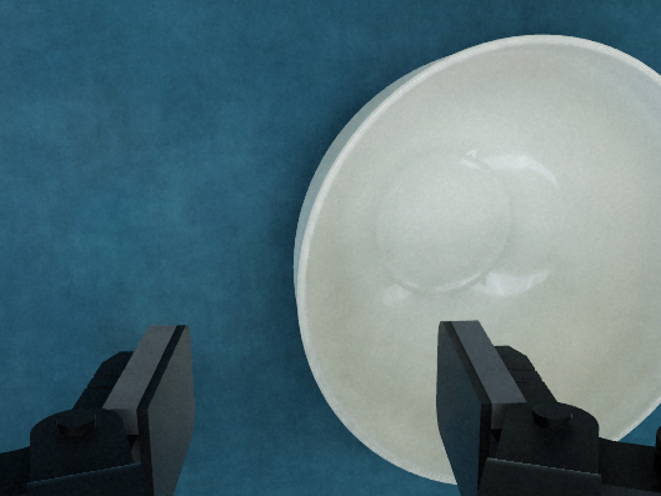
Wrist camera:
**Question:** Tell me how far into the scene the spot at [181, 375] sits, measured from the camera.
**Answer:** 145 millimeters.

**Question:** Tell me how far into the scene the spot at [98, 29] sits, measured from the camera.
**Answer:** 227 millimeters.

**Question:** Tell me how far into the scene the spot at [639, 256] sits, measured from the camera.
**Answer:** 250 millimeters.

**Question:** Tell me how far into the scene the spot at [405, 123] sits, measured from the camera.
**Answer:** 242 millimeters.

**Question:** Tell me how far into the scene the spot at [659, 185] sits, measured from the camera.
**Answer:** 238 millimeters.

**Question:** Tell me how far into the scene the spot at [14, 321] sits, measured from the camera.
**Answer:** 242 millimeters.

